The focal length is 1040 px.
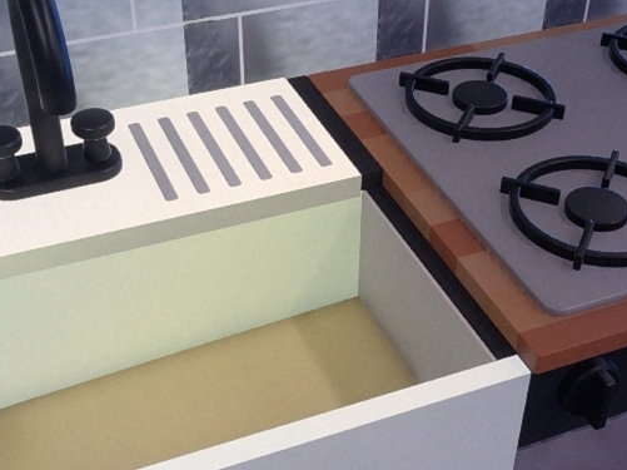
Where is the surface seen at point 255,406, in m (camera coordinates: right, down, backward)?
(-0.031, 0.093, -0.562)

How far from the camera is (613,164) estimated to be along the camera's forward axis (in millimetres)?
560

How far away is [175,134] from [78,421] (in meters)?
0.172

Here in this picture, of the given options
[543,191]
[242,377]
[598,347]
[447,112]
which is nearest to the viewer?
[598,347]

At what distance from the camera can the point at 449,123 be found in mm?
597

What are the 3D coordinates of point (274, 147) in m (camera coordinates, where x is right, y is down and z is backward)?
(-0.022, -0.050, -0.597)

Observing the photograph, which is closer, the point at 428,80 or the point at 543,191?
the point at 543,191

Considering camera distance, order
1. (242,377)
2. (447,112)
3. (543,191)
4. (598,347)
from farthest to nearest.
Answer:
(447,112) > (242,377) > (543,191) > (598,347)

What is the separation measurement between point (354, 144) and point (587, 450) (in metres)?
0.214

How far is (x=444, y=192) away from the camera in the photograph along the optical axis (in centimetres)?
55.5

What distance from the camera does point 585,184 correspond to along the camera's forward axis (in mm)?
560

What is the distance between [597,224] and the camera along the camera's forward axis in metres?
0.523

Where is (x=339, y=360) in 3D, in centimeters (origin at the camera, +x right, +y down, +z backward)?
(1.5, 7.1, -58.7)

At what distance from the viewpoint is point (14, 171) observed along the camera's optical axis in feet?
1.819

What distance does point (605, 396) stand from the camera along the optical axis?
0.495 meters

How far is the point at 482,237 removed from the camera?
0.525 meters

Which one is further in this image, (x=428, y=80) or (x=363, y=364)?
(x=428, y=80)

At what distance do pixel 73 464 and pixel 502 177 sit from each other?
27.1 cm

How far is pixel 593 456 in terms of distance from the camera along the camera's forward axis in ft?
1.840

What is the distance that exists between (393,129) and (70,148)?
18.4cm

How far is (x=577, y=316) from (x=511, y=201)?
8.0 centimetres

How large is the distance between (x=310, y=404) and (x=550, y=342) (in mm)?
150
